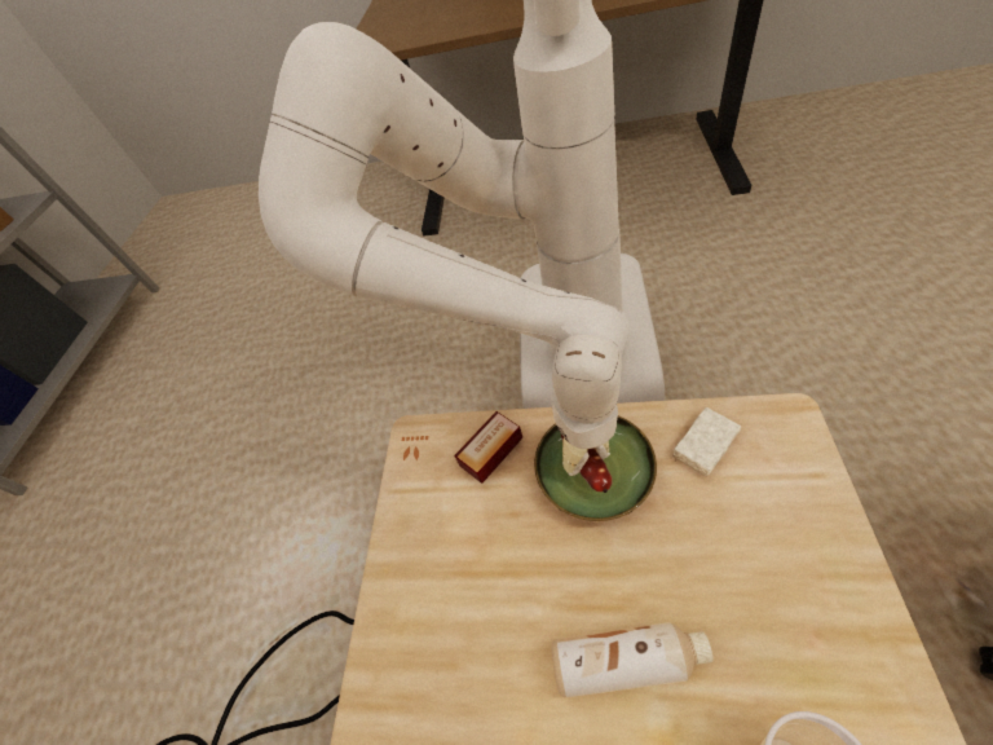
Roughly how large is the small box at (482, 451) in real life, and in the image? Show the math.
Actual span: about 12.3 cm
Edge pixels: (466, 471), (511, 420)
Span in pixels = sqrt((511 - 466)^2 + (471 - 420)^2) = 68 px
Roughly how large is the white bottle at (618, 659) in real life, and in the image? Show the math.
Actual span: about 18.2 cm
Edge pixels: (553, 669), (694, 649)
Span in pixels = sqrt((694 - 553)^2 + (669 - 649)^2) = 142 px
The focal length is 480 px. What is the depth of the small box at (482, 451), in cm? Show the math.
Distance = focal length * actual span / span in pixels = 480 * 12.3 / 68 = 86.8 cm
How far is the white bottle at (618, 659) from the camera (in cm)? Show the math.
Distance = focal length * actual span / span in pixels = 480 * 18.2 / 142 = 61.5 cm
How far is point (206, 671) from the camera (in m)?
1.179
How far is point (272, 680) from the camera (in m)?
1.141
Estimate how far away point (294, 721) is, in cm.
107.6
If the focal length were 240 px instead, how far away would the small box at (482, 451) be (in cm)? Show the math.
Distance = focal length * actual span / span in pixels = 240 * 12.3 / 68 = 43.4 cm
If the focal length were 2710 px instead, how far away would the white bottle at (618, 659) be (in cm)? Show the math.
Distance = focal length * actual span / span in pixels = 2710 * 18.2 / 142 = 347.3 cm
